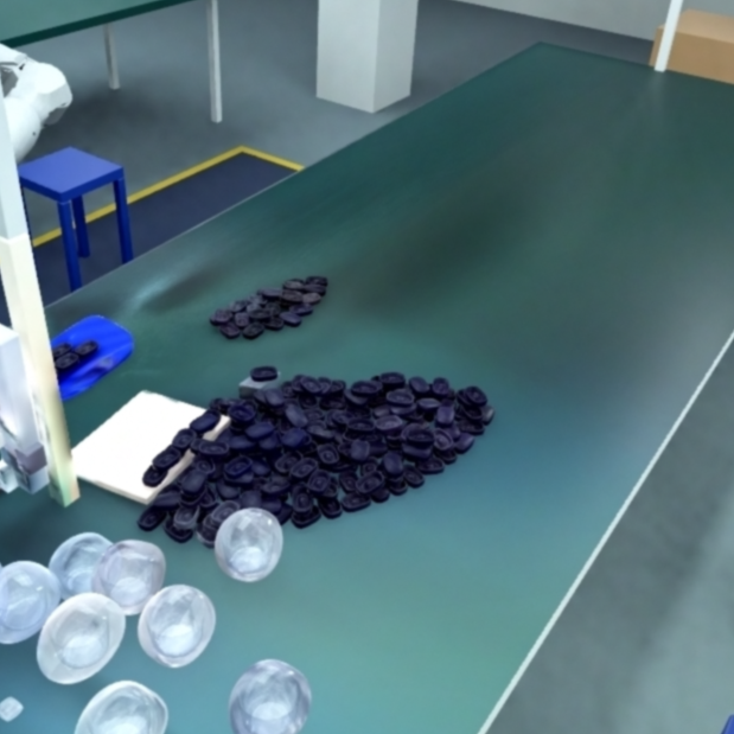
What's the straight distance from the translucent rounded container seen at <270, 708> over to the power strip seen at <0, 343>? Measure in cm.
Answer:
approx. 58 cm
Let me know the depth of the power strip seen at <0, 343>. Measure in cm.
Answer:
approx. 115 cm
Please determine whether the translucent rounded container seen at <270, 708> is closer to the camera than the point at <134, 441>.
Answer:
yes
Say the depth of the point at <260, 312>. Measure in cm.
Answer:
approx. 186 cm
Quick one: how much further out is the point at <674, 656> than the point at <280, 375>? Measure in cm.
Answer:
approx. 50 cm
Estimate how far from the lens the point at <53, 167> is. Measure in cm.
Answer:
approx. 313 cm
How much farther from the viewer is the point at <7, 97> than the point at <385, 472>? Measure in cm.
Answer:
approx. 22 cm
